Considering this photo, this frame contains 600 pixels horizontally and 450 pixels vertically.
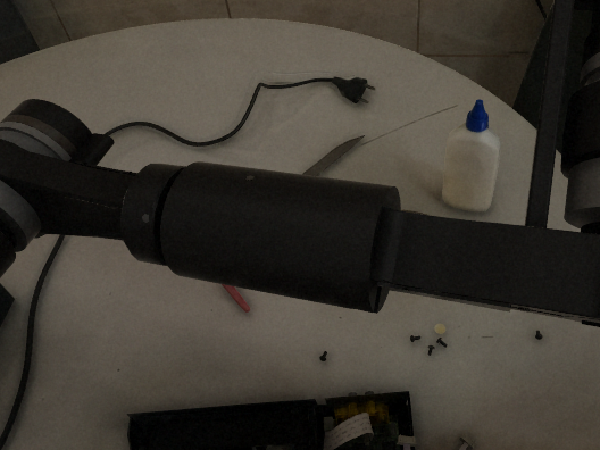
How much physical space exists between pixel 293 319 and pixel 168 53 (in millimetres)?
498

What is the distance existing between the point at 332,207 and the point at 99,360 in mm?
402

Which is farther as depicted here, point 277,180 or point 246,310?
point 246,310

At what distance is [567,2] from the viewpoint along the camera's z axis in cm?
25.2

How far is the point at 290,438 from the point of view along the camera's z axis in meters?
0.49

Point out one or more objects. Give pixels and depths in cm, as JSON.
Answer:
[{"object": "black handled knife", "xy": [314, 169], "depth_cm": 68.8}, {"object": "white glue bottle", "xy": [480, 157], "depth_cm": 55.7}]

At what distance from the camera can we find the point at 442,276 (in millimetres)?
247

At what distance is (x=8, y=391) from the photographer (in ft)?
1.88

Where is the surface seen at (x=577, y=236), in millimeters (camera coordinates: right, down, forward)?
(109, 5, 225)

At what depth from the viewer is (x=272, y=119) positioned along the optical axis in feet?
2.49

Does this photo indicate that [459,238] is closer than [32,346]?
Yes

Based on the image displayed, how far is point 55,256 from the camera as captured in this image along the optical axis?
0.67 meters

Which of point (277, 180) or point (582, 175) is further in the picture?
point (277, 180)

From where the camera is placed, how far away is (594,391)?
491mm

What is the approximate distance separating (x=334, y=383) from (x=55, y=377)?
0.26 m

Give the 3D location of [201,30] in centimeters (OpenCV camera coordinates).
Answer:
(-15.1, -30.1, 91.1)

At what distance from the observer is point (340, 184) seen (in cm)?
27.0

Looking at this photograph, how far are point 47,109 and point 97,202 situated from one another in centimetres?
8.5
